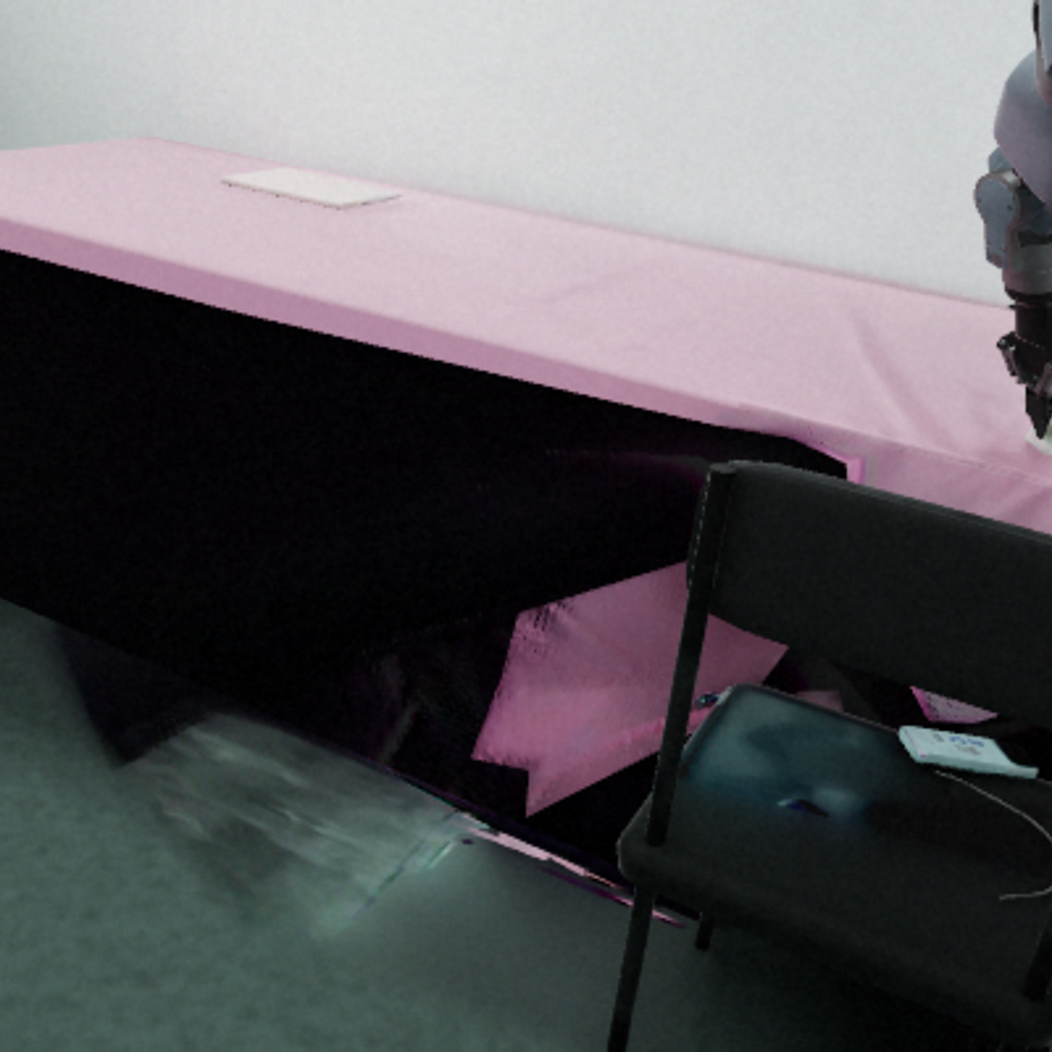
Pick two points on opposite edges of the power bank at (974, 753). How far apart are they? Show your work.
True size ≈ 14.8 cm
Edge pixels: (902, 742), (1035, 763)
Apparent size = √((1035 − 902)² + (763 − 742)²) = 135 px
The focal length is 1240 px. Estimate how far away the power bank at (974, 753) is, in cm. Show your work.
Depth = focal length × true size ÷ apparent size = 1240 × 14.8 ÷ 135 = 135.9 cm
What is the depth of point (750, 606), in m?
1.089
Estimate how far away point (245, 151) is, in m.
2.638
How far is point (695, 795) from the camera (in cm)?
129.4
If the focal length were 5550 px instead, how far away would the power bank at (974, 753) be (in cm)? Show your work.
Depth = focal length × true size ÷ apparent size = 5550 × 14.8 ÷ 135 = 608.4 cm
